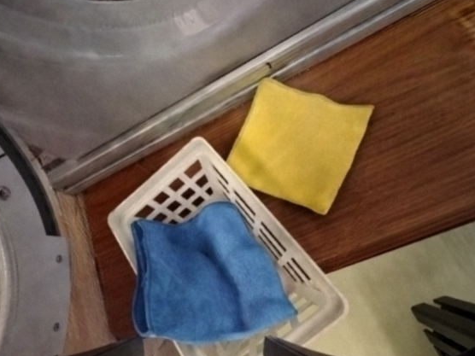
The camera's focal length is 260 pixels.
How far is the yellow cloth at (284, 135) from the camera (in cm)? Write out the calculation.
True size ≈ 9.8 cm
Endpoints: (246, 119), (351, 163)
Apparent size = √((351 - 246)² + (163 - 119)²) = 114 px
Distance = focal length · true size / apparent size = 260 · 9.8 / 114 = 22.4 cm
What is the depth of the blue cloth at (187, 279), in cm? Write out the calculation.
True size ≈ 9.5 cm
Endpoints: (134, 291), (272, 260)
Apparent size = √((272 - 134)² + (291 - 260)²) = 141 px
Distance = focal length · true size / apparent size = 260 · 9.5 / 141 = 17.5 cm
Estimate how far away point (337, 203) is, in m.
0.210
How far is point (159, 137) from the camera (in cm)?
26.2
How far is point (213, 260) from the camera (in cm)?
20.5
